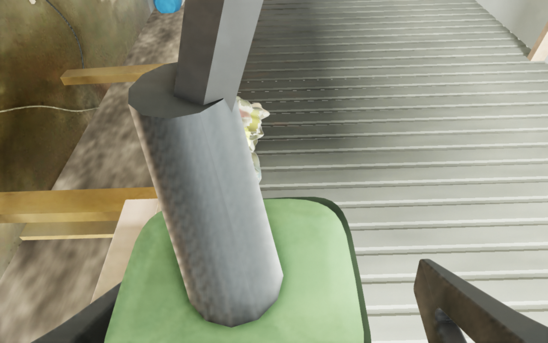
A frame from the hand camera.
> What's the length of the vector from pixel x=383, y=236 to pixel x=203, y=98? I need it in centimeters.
156.1 cm
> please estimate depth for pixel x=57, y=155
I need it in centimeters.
150.8 cm
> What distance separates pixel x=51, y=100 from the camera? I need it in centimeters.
147.6 cm
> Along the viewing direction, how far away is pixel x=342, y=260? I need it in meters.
0.064 m
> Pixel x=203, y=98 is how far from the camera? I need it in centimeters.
2.9 cm
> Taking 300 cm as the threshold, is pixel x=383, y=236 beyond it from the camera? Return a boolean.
false
